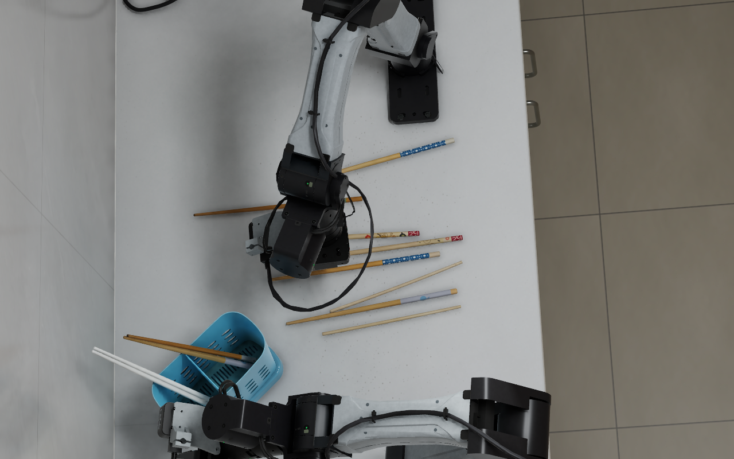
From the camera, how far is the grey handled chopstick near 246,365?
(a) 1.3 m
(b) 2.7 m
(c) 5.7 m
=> b
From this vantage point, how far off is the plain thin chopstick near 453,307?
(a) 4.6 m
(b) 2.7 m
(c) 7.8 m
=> b
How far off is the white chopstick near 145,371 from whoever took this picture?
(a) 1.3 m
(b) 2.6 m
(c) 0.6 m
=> b
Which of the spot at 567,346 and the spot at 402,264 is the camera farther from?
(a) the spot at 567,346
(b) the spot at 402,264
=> a
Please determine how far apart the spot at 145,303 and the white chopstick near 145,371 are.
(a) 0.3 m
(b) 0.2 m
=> b
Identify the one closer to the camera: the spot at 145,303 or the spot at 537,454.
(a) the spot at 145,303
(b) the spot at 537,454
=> b
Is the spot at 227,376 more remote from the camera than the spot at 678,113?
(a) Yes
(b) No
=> b
